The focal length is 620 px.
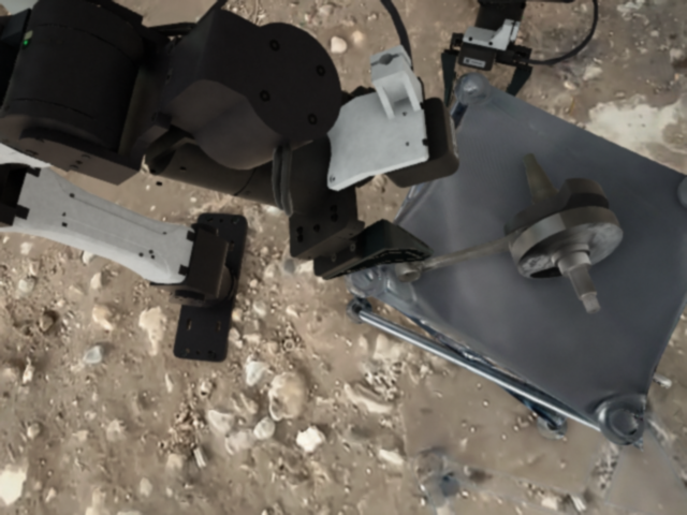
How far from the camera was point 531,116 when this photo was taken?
64.5cm

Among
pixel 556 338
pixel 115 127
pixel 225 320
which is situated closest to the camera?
pixel 115 127

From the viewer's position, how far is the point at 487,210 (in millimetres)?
641

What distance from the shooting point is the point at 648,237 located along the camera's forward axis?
0.60 metres

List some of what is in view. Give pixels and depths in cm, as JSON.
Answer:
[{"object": "metal crankshaft", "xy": [563, 249], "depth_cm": 55.6}]

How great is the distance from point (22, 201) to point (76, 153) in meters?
0.25

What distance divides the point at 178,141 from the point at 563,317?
430 mm

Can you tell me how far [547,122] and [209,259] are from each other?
0.39 m

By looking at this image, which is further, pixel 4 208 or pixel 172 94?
pixel 4 208

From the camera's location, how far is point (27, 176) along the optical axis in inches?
20.57

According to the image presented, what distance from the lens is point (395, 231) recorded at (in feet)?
1.31

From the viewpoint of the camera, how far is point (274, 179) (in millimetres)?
293

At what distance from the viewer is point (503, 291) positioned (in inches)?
24.34

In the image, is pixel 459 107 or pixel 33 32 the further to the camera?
pixel 459 107

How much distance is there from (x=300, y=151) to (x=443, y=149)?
87 millimetres

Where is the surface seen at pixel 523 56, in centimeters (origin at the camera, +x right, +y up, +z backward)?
(22.6, 25.3, -77.3)

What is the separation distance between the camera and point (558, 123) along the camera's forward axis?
63.9 cm

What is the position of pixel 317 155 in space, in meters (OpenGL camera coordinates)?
(-0.016, 0.063, -0.379)
